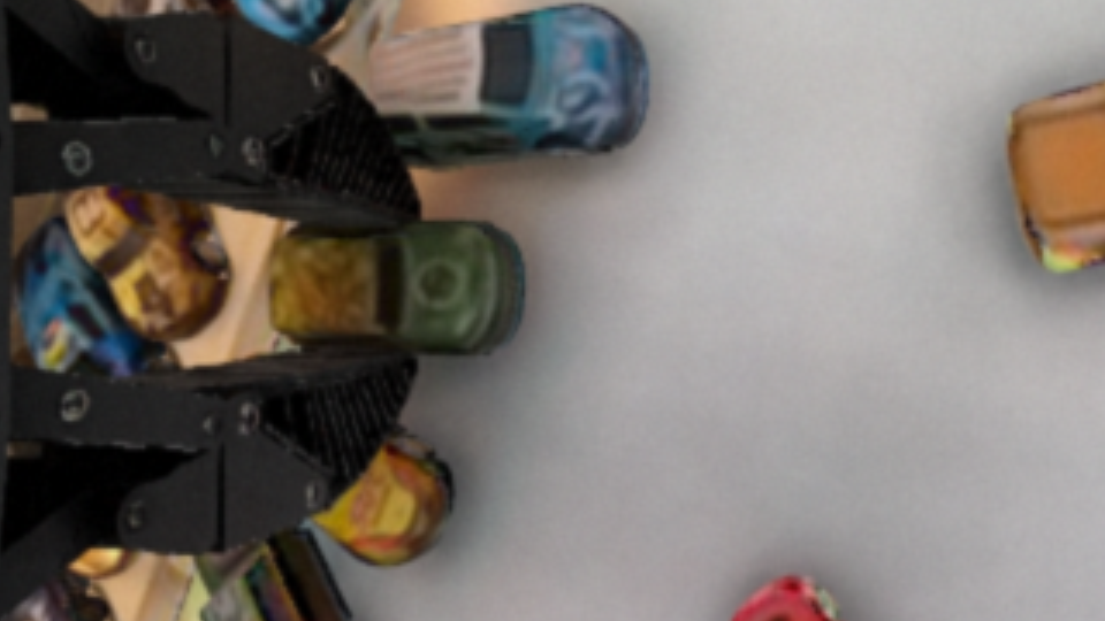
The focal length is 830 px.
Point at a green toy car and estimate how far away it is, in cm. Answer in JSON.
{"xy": [409, 288], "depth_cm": 18.3}
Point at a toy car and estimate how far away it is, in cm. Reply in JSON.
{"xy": [519, 77], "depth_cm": 17.1}
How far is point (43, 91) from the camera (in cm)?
10.9
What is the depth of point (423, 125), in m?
0.175
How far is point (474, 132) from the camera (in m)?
0.175
